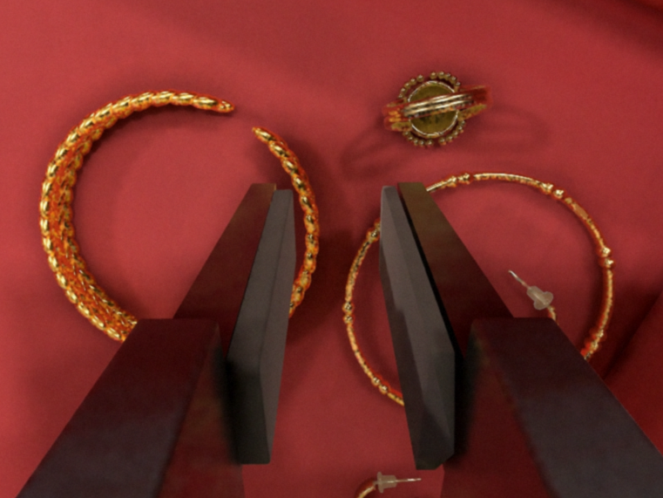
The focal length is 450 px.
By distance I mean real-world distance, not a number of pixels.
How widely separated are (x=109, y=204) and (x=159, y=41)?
0.04 m

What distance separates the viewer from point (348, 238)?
10.3cm

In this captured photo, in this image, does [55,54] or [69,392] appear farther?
[69,392]

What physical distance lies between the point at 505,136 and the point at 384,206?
0.132 ft

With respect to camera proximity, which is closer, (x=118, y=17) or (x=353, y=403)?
(x=118, y=17)

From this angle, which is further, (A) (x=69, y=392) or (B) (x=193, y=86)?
(A) (x=69, y=392)

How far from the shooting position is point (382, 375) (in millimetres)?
113

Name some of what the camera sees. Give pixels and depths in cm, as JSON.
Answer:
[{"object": "gold cuff bracelet", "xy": [63, 269], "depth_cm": 9.7}, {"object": "thin gold bangle", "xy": [604, 256], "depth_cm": 9.9}, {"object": "gold hoop earring", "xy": [539, 296], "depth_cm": 10.1}, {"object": "gold ring", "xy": [432, 108], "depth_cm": 7.3}]

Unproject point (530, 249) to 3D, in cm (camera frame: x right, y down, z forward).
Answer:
(4.5, 0.0, 10.3)

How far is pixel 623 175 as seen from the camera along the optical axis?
9.8 cm

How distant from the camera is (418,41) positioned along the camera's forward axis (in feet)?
0.30

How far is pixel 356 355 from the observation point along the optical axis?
10.5 centimetres

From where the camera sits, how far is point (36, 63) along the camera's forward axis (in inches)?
3.63

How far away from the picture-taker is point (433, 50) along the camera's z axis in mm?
91

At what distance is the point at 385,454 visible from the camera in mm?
120

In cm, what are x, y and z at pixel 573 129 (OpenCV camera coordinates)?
(5.1, -2.5, 9.5)

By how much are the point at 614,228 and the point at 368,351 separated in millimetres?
62
